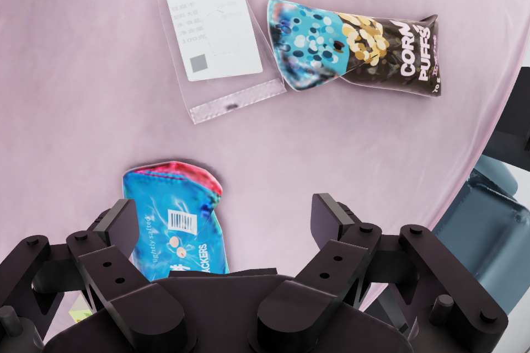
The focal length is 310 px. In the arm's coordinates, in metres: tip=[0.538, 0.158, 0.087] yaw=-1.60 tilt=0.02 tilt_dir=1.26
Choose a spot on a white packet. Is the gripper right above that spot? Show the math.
White packet: at (205, 55)
Going straight down, the gripper lands at: (226, 144)
Gap right in the image ≈ -0.017 m
Gap up in the image ≈ 0.088 m
Image right, in the arm's axes = (cos(yaw), sin(yaw)) = (cos(-1.60), sin(-1.60)) = (-0.029, -1.000)
Image up, in the arm's axes = (-sin(yaw), cos(yaw)) = (1.000, -0.029)
Move = gap right × image right + gap up × image up = -0.017 × (-0.029, -1.000) + 0.088 × (1.000, -0.029) = (0.088, 0.014) m
Target = tip + move = (0.538, 0.158) + (0.088, 0.014) = (0.626, 0.172) m
Distance to move = √(0.088² + 0.014²) = 0.089 m
Lined up (within 0.02 m)? 0.089 ≥ 0.02, so no
